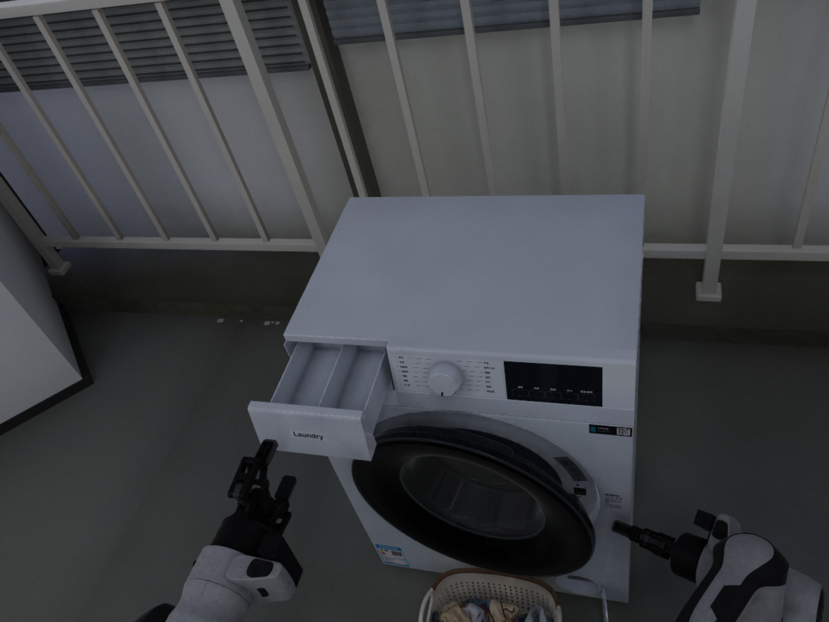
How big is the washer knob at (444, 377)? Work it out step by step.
Real span: about 5.7 cm
Endpoints: (437, 393), (452, 362)
Span in the image = sqrt((452 - 437)^2 + (393 - 362)^2) = 34 px
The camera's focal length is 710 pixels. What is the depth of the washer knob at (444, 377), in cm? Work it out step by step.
Distance = focal length * real span / span in the image = 710 * 5.7 / 34 = 119.0 cm
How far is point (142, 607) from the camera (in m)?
1.87
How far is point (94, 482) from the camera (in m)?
2.20
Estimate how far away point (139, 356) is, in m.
2.56
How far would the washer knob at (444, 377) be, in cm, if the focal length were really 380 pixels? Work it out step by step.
Distance = focal length * real span / span in the image = 380 * 5.7 / 34 = 63.7 cm
